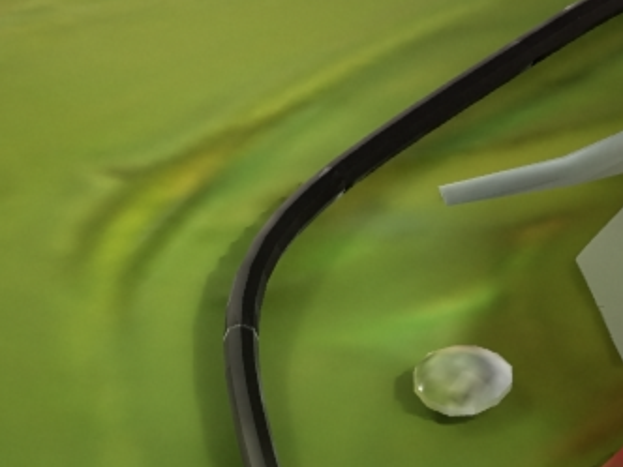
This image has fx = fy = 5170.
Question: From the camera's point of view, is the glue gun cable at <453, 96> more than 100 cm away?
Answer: no

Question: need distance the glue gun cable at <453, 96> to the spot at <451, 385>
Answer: 6.5 cm

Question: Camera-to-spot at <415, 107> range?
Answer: 67.4 cm

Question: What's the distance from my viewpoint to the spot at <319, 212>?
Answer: 65.9 cm

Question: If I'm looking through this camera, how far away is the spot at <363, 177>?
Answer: 66.6 cm

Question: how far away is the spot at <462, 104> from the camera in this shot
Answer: 67.8 cm

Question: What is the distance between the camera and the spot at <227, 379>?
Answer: 62.7 cm

